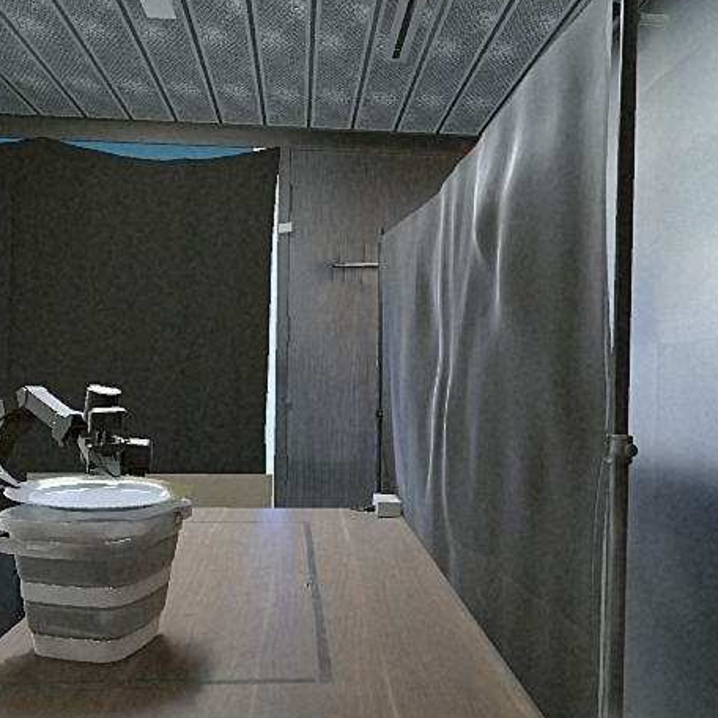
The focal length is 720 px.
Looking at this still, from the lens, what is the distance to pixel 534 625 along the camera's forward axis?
100.2cm

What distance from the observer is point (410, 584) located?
138.6 cm

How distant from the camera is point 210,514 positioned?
2071 mm

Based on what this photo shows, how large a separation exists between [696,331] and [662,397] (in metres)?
0.249

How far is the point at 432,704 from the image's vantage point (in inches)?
34.38

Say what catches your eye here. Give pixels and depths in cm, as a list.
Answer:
- white plate (33, 493): 105.4 cm

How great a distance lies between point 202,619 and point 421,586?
0.428m

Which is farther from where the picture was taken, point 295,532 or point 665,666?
point 665,666

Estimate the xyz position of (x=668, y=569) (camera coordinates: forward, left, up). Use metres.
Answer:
(1.985, -0.858, -0.584)

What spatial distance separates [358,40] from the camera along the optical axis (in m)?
2.506

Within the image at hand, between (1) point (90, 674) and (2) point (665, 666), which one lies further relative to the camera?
(2) point (665, 666)

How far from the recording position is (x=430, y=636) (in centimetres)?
110.6

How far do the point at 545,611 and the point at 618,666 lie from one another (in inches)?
7.61

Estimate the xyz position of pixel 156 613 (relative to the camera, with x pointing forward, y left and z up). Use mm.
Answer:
(1073, 303, -381)

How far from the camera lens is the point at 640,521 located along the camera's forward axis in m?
2.160

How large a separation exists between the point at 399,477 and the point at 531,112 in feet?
4.148

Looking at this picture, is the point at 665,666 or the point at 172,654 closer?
the point at 172,654

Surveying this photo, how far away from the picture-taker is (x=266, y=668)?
0.976 meters
